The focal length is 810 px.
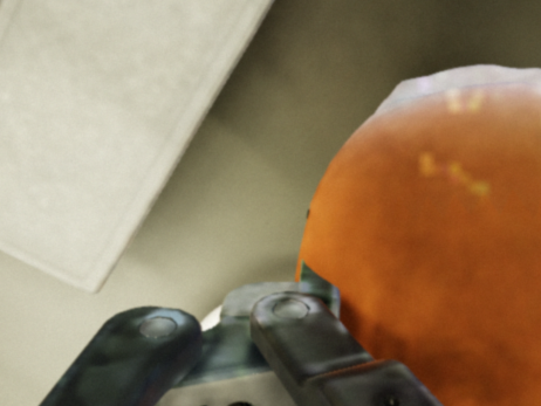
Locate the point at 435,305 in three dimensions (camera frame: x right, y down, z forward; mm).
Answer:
(24, 15, 118)

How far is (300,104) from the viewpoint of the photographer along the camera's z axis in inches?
8.29

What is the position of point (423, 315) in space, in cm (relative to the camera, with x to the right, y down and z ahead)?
(2.3, 1.7, 11.9)

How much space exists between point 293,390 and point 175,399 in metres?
0.02

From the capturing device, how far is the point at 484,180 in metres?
0.12

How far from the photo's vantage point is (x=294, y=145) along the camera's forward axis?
8.47 inches

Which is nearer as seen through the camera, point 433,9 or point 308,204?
point 433,9

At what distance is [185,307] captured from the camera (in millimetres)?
237

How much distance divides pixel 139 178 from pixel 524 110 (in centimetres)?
9.8

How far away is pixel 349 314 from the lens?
12.9 centimetres

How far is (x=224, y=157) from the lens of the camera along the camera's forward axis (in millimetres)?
218

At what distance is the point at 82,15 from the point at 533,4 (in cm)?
10.8

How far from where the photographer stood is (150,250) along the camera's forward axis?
0.758 ft

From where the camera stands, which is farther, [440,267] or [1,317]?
[1,317]

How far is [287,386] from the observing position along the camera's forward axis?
0.355 ft

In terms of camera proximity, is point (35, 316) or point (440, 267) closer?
point (440, 267)

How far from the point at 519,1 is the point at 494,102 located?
0.271 feet
